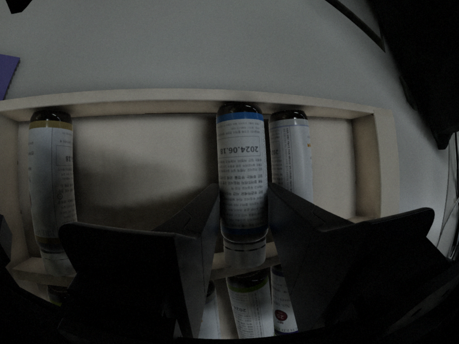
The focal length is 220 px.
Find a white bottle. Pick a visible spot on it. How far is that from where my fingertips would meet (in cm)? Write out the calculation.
Where the fingertips would meet: pixel (240, 193), depth ≈ 11.0 cm
White bottle: pixel (241, 204), depth ≈ 9.2 cm
Ahead = object depth - fingertip depth = 9.2 - 11.0 = -1.8 cm
Right of the fingertips ≈ -0.2 cm
Down from the fingertips ≈ 0.1 cm
Straight-line distance = sqrt(ahead^2 + right^2 + down^2) = sqrt((-1.8)^2 + (-0.2)^2 + 0.1^2) = 1.8 cm
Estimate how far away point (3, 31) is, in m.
0.090
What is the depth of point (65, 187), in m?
0.082
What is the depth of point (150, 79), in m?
0.117
